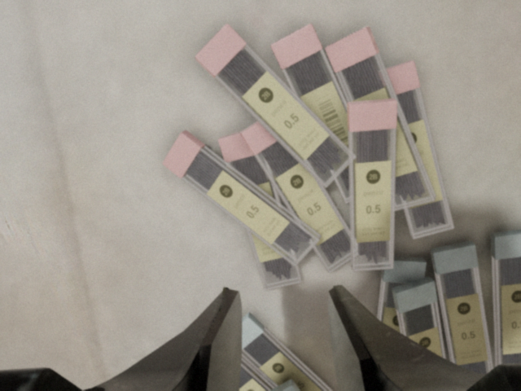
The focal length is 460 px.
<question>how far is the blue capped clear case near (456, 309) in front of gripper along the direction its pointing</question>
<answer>30 millimetres or so.</answer>
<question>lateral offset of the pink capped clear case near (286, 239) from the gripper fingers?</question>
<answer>That's 5 millimetres right.</answer>
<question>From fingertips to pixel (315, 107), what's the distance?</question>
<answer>roughly 80 millimetres</answer>
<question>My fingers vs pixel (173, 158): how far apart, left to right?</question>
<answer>It comes to 43 millimetres left.</answer>
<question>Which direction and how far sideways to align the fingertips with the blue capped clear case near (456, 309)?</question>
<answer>Should be 82 millimetres right.</answer>
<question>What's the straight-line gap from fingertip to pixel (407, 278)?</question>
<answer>I estimate 88 millimetres.</answer>
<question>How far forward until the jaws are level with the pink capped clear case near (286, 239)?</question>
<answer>About 44 millimetres, forward only.</answer>
